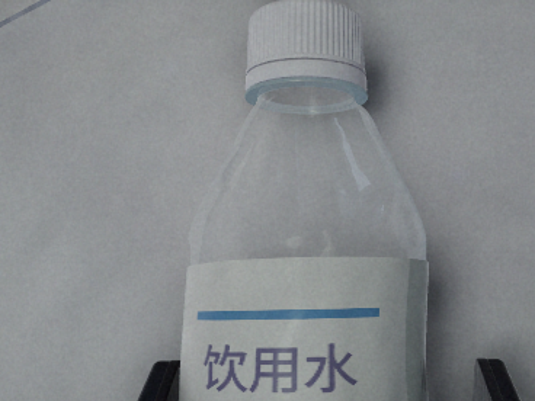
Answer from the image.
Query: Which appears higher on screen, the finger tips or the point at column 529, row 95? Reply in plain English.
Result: The point at column 529, row 95 is higher in the picture.
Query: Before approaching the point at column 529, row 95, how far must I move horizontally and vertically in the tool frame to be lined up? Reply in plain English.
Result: Aligning the claw with the point at column 529, row 95 in the tool frame takes 6.2 cm right and 6.8 cm up.
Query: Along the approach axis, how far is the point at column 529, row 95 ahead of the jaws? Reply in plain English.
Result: In the gripper's forward direction, the gap from the tips to the point at column 529, row 95 measures 4.9 cm.
